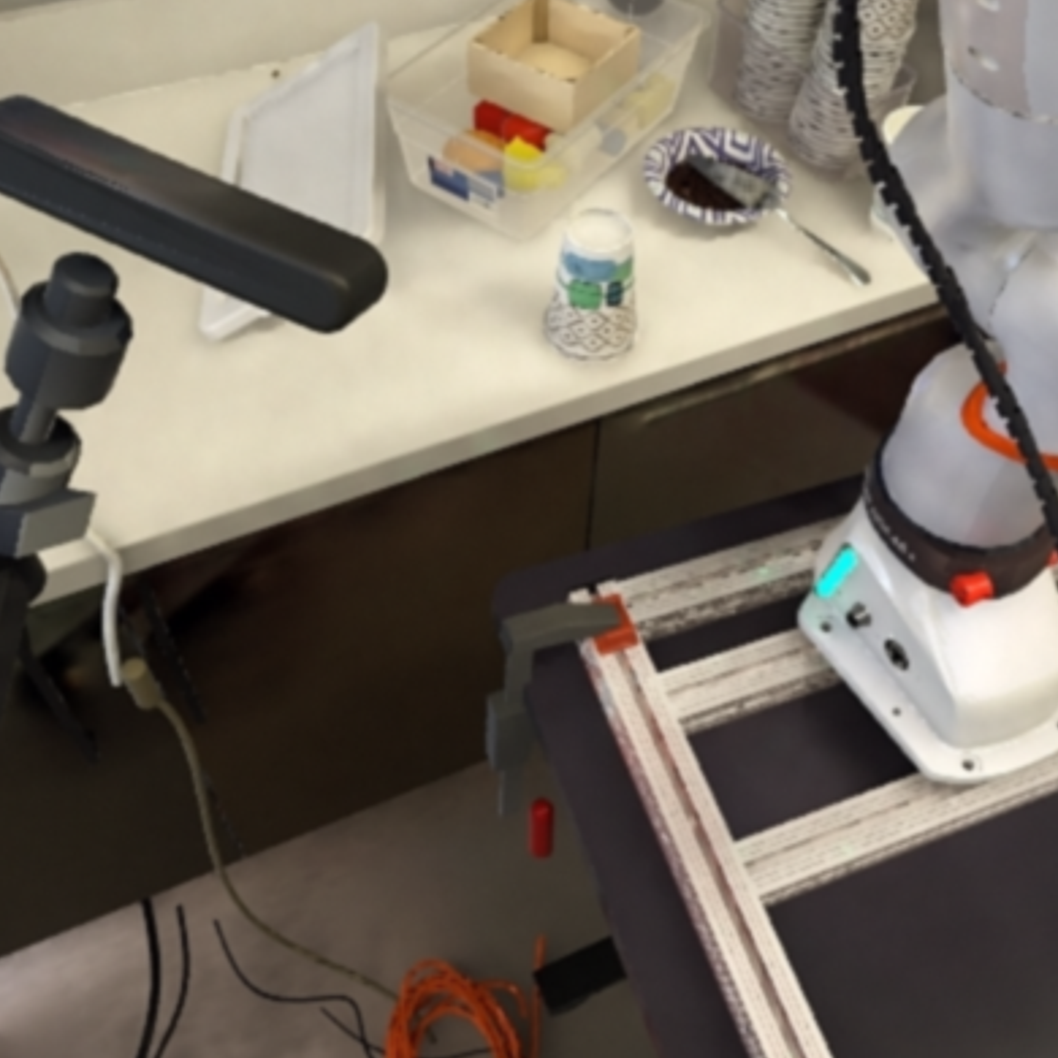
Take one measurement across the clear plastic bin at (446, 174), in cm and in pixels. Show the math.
Real size ≈ 21.0 cm
Opposite edges: (480, 8), (615, 159)
Size in the image = √((615 - 480)² + (159 - 8)²) = 203 px
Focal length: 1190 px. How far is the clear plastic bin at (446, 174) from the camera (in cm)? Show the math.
Distance = focal length × real size / size in the image = 1190 × 21.0 / 203 = 123.1 cm
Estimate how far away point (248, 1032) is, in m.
1.503
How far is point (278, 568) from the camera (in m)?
1.099
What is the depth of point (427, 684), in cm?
139.5
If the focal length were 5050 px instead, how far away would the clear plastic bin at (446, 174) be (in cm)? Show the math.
Distance = focal length × real size / size in the image = 5050 × 21.0 / 203 = 522.4 cm
